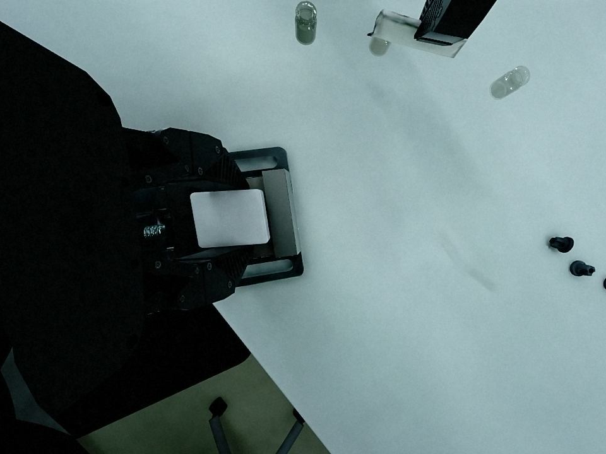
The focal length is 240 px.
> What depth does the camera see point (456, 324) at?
10.4 inches.
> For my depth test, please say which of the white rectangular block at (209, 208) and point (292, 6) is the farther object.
Point (292, 6).
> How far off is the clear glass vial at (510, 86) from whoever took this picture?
9.0 inches.
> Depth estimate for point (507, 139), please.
10.0 inches.
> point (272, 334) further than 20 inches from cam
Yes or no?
No.
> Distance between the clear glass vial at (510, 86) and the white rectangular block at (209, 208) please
12.6 inches.
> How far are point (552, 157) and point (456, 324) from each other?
8.9 inches.
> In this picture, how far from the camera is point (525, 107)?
9.9 inches.
